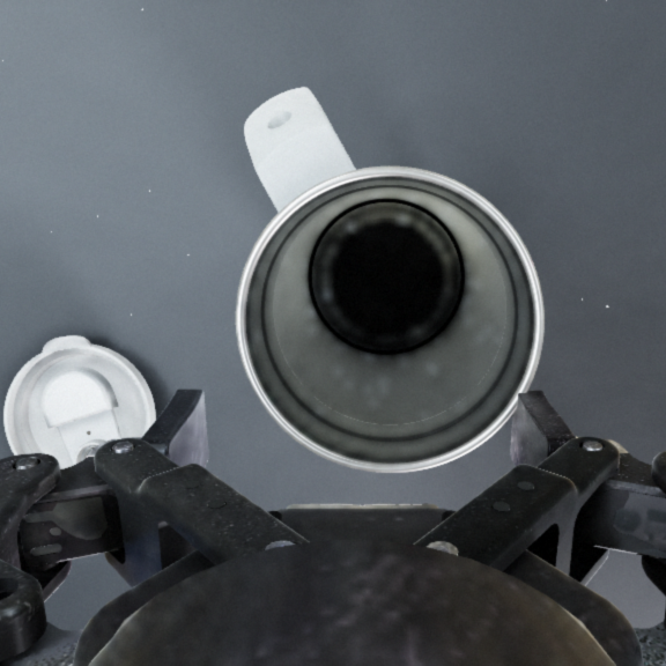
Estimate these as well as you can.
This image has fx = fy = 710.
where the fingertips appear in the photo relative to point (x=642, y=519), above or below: above
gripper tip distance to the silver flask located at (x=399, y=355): 0.206 meters
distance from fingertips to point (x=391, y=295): 0.210 meters
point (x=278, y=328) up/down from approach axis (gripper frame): up by 0.013 meters
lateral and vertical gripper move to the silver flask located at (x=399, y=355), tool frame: right by 0.019 meters; down by 0.049 meters
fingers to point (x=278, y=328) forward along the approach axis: 0.037 meters
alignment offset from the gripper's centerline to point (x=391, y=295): right by 0.014 meters; down by 0.016 meters
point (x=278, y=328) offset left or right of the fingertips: left by 0.029 meters
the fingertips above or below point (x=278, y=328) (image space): below
